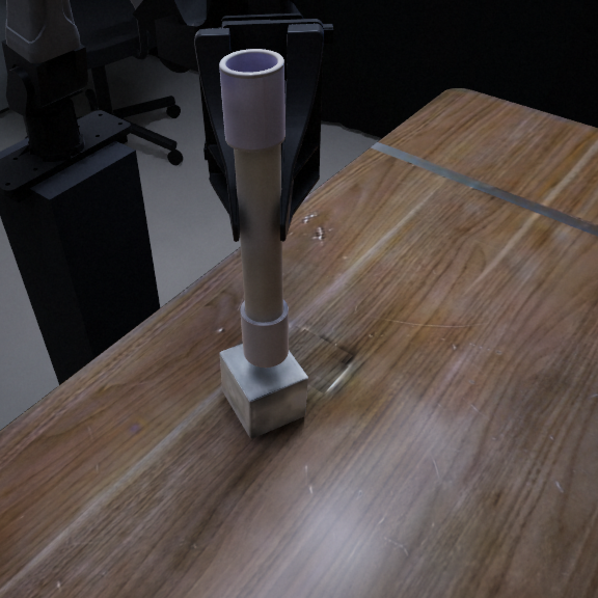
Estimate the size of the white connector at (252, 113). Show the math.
Physical span ≈ 5.4 cm
Endpoints: (251, 49), (253, 152)
Span in pixels = √((253 - 251)² + (152 - 49)²) = 103 px
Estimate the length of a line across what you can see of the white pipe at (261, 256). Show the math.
Physical span ≈ 2.6 cm
Endpoints: (242, 257), (282, 255)
Span in pixels = √((282 - 242)² + (257 - 255)²) = 40 px
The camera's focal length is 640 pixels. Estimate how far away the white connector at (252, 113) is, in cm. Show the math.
Distance from the camera = focal length × physical span / span in pixels = 640 × 5.4 / 103 = 33.6 cm
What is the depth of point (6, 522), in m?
0.460
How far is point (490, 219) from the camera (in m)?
0.701
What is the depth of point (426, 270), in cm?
64.4
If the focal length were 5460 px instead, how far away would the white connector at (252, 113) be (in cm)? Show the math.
Distance from the camera = focal length × physical span / span in pixels = 5460 × 5.4 / 103 = 286.3 cm
